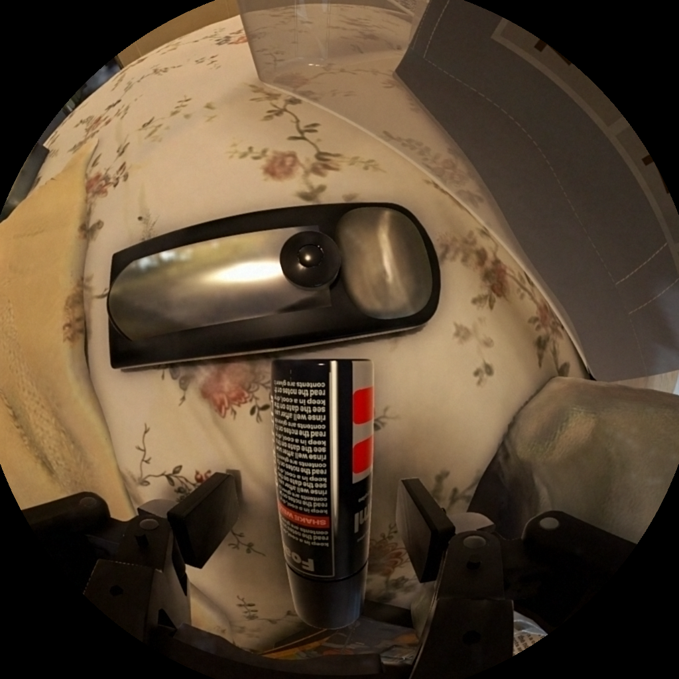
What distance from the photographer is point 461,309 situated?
0.112 metres

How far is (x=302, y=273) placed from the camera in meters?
0.081

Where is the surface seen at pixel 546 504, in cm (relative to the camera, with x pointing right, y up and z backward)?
(7.9, -6.3, -5.6)

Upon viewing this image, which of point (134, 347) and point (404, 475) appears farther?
point (404, 475)

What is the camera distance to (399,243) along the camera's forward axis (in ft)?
0.292

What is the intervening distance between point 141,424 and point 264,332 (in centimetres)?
7.4

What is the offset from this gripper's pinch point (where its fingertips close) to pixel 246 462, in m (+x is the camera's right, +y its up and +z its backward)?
(-0.029, 0.011, -0.004)

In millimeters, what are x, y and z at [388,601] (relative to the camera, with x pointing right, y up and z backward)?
(30, -162, -90)

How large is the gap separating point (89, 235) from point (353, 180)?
0.525ft

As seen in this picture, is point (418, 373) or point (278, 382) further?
point (418, 373)

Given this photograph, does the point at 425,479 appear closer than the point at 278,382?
No

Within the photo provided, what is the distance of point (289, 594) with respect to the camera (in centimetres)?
8.0

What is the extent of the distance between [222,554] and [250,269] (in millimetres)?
130

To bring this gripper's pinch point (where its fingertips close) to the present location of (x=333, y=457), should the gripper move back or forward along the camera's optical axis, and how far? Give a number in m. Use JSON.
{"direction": "back", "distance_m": 0.020}

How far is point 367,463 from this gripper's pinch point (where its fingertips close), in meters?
0.032

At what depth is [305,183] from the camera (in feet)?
0.358

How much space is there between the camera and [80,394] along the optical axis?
6.9 centimetres

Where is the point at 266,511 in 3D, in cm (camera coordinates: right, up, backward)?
(-3.1, -7.3, -8.5)

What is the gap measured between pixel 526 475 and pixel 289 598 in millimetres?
135

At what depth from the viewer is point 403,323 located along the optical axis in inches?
3.70

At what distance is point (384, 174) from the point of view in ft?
0.366

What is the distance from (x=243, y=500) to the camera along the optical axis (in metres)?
0.084

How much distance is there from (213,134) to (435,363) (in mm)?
187

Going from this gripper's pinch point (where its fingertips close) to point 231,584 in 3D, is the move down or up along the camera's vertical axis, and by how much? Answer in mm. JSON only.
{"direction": "down", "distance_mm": 66}

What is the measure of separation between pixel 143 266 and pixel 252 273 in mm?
51
